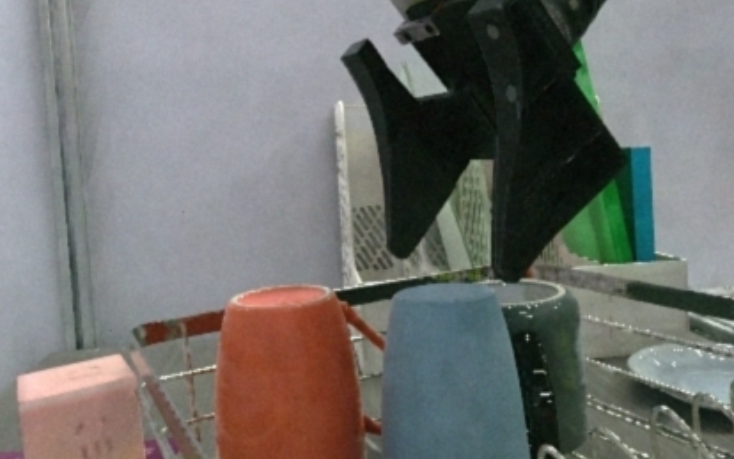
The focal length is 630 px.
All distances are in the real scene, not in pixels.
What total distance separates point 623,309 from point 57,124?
0.667 meters

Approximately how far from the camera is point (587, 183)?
0.954 feet

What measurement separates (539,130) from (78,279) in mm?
663

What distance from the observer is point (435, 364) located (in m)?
0.297

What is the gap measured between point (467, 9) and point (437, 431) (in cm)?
19.3

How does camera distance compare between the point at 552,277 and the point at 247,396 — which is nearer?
the point at 247,396

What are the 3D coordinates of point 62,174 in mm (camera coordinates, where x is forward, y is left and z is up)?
(771, 366, 67)

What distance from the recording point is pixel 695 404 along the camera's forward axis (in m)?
0.277

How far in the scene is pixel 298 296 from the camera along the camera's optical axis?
1.173ft

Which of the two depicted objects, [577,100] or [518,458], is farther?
[518,458]

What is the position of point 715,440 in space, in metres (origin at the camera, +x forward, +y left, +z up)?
(0.435, -0.241, -0.145)

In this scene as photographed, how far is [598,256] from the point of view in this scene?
665 mm

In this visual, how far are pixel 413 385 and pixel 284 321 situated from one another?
7.3 cm

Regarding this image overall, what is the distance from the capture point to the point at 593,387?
1.783 ft

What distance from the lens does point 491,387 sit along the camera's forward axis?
0.299 meters

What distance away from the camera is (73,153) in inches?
30.03

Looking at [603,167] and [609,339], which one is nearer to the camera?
[603,167]
